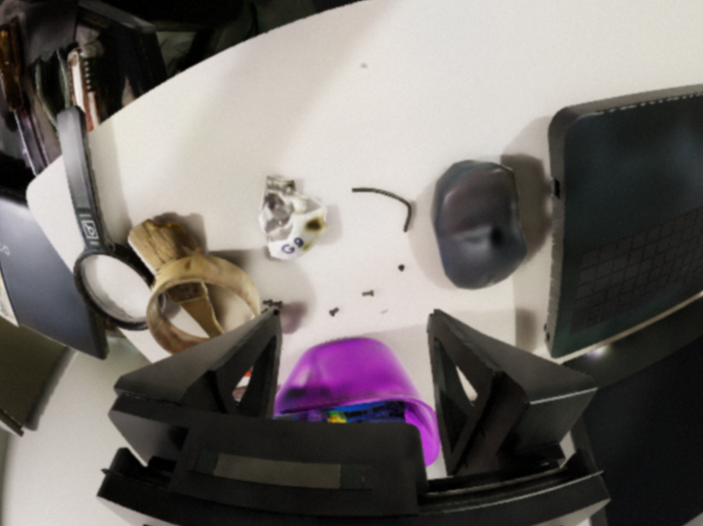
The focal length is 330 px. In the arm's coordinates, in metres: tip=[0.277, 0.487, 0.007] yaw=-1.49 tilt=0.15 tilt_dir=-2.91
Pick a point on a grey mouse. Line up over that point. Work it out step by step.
Grey mouse: at (484, 197)
Spot straight below the gripper: (351, 209)
Offset right in the image ≈ 0.080 m
Offset up in the image ≈ 0.024 m
Image right, in the arm's axes = (cos(yaw), sin(yaw)) = (cos(-1.49), sin(-1.49)) = (0.081, -0.997)
Image up, in the arm's axes = (-sin(yaw), cos(yaw)) = (0.997, 0.081)
Move = offset right · image right + offset up · image up = 0.080 · (0.081, -0.997) + 0.024 · (0.997, 0.081) = (0.030, -0.078) m
Goal = tip + move = (0.277, 0.487) + (0.030, -0.078) = (0.307, 0.409) m
Distance to move = √(0.030² + (-0.078)²) = 0.084 m
Already lined up (within 0.02 m)? 0.084 ≥ 0.02, so no
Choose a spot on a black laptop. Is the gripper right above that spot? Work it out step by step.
Black laptop: at (702, 215)
Spot straight below the gripper: (351, 209)
Offset right in the image ≈ 0.324 m
Offset up in the image ≈ 0.027 m
Image right, in the arm's axes = (cos(yaw), sin(yaw)) = (cos(-1.49), sin(-1.49)) = (0.081, -0.997)
Image up, in the arm's axes = (-sin(yaw), cos(yaw)) = (0.997, 0.081)
Move = offset right · image right + offset up · image up = 0.324 · (0.081, -0.997) + 0.027 · (0.997, 0.081) = (0.053, -0.321) m
Goal = tip + move = (0.277, 0.487) + (0.053, -0.321) = (0.330, 0.166) m
Distance to move = √(0.053² + (-0.321)²) = 0.325 m
Lined up (within 0.02 m)? 0.325 ≥ 0.02, so no
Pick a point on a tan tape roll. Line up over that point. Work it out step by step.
Tan tape roll: at (163, 335)
Spot straight below the gripper: (351, 209)
Offset right in the image ≈ -0.154 m
Offset up in the image ≈ -0.083 m
Image right, in the arm's axes = (cos(yaw), sin(yaw)) = (cos(-1.49), sin(-1.49)) = (0.081, -0.997)
Image up, in the arm's axes = (-sin(yaw), cos(yaw)) = (0.997, 0.081)
Move = offset right · image right + offset up · image up = -0.154 · (0.081, -0.997) + (-0.083) · (0.997, 0.081) = (-0.095, 0.147) m
Goal = tip + move = (0.277, 0.487) + (-0.095, 0.147) = (0.182, 0.634) m
Distance to move = √((-0.095)² + 0.147²) = 0.175 m
Already lined up (within 0.02 m)? 0.175 ≥ 0.02, so no
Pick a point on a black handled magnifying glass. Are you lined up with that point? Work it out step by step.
Black handled magnifying glass: at (115, 281)
Spot straight below the gripper: (351, 209)
Offset right in the image ≈ -0.201 m
Offset up in the image ≈ -0.047 m
Image right, in the arm's axes = (cos(yaw), sin(yaw)) = (cos(-1.49), sin(-1.49)) = (0.081, -0.997)
Image up, in the arm's axes = (-sin(yaw), cos(yaw)) = (0.997, 0.081)
Move = offset right · image right + offset up · image up = -0.201 · (0.081, -0.997) + (-0.047) · (0.997, 0.081) = (-0.063, 0.197) m
Goal = tip + move = (0.277, 0.487) + (-0.063, 0.197) = (0.214, 0.684) m
Distance to move = √((-0.063)² + 0.197²) = 0.207 m
Lined up (within 0.02 m)? 0.207 ≥ 0.02, so no
